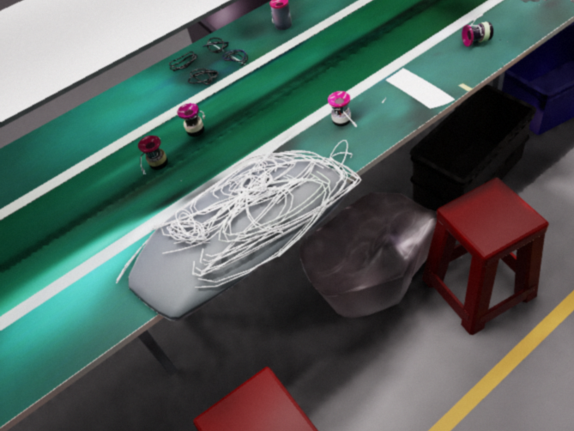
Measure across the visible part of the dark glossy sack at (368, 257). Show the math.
Physical size ≈ 58.3 cm
Edge pixels: (321, 295), (430, 209)
Size in pixels = √((430 − 321)² + (295 − 209)²) = 139 px
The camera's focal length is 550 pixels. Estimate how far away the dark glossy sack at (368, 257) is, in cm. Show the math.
Depth = focal length × physical size / size in pixels = 550 × 58.3 / 139 = 230.7 cm
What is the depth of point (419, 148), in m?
2.43
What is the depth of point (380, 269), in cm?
208.3
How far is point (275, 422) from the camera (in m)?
1.60
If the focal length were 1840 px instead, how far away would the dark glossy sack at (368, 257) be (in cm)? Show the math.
Depth = focal length × physical size / size in pixels = 1840 × 58.3 / 139 = 771.7 cm
